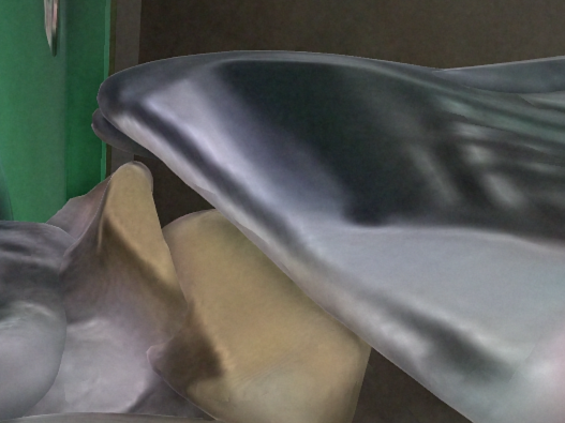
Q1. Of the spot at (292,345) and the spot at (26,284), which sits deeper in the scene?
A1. The spot at (26,284).

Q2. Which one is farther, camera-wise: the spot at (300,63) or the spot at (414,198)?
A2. The spot at (300,63).

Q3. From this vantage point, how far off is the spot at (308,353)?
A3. 21.2 centimeters.

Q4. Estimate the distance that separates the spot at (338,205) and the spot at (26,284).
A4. 12.1 centimeters.

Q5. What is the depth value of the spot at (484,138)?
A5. 26.9 centimeters.

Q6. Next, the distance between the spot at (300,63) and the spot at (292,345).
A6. 13.0 centimeters.

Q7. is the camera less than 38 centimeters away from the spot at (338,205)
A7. Yes.

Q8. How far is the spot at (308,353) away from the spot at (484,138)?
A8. 10.4 centimeters.

